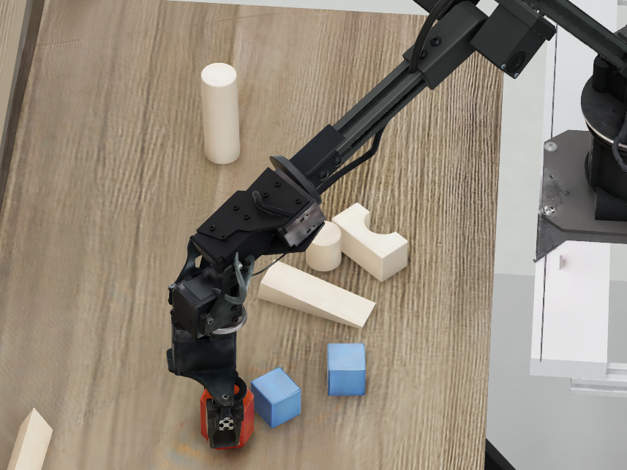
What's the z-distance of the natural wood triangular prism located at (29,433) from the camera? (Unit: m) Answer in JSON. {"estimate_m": 2.52}
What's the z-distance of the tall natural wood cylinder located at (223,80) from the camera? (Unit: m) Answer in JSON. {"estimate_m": 2.70}
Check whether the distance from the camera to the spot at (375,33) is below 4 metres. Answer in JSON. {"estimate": true}
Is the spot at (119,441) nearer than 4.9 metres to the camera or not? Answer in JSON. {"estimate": true}
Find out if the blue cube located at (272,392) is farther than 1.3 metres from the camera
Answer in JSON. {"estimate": true}
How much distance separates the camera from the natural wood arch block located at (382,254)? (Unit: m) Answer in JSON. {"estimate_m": 2.64}
